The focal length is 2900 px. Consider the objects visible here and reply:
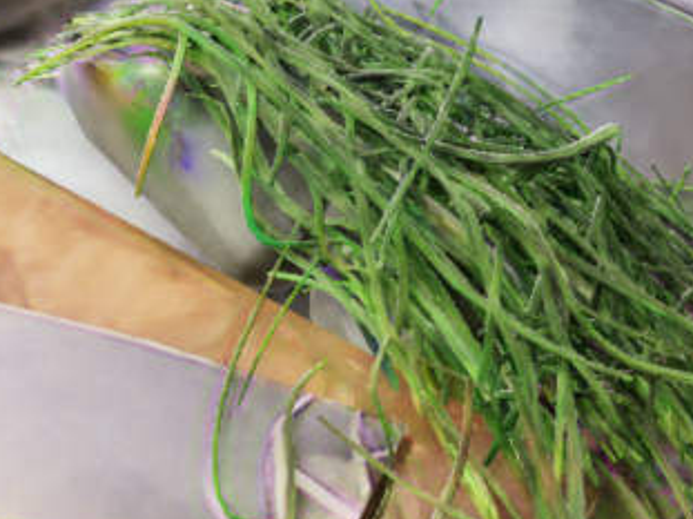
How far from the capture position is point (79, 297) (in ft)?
3.816

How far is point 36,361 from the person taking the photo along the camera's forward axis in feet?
3.723

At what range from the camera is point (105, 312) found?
45.65 inches

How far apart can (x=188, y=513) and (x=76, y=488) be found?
4.3cm

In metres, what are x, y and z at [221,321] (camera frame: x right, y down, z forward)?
(-0.050, 0.025, 1.162)

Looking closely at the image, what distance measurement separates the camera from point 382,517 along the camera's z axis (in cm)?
111.3

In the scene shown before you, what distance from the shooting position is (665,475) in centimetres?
115.4

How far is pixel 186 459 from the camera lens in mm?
1110

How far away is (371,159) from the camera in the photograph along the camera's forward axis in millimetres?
1175

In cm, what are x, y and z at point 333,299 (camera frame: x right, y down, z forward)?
(-0.5, 1.6, 116.8)

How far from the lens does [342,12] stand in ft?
4.078

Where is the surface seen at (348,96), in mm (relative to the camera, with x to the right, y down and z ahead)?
(1, -66, 1178)

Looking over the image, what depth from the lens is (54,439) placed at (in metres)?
1.110
